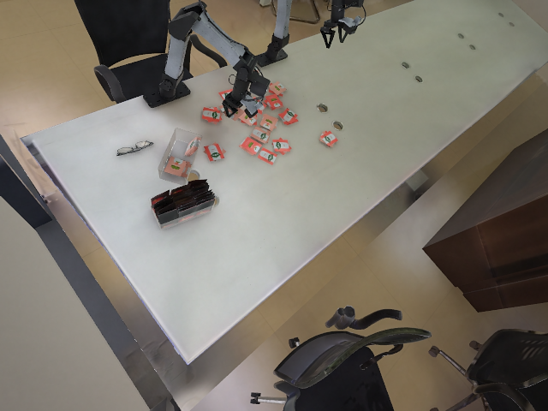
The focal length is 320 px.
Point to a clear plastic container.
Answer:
(175, 150)

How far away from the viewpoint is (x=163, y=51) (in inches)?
75.31

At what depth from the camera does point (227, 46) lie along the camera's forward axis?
1.091 m

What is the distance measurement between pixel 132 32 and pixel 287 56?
0.835 m

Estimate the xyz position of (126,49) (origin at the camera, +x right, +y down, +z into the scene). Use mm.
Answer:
(-817, -864, 1774)

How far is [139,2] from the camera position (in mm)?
1617

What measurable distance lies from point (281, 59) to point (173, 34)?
2.523 feet

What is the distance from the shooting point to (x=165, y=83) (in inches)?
51.10

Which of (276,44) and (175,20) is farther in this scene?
(276,44)

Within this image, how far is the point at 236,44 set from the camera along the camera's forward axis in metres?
1.112

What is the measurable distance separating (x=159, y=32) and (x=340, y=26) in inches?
40.52

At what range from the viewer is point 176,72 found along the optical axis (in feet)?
4.112

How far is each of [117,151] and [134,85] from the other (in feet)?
2.301

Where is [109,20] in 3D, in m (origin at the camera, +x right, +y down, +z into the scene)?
(-0.811, -0.908, 1.578)

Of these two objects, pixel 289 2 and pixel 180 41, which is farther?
pixel 289 2

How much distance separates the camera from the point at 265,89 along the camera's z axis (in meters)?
1.206

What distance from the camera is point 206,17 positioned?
3.442 ft

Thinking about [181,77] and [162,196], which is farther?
[181,77]
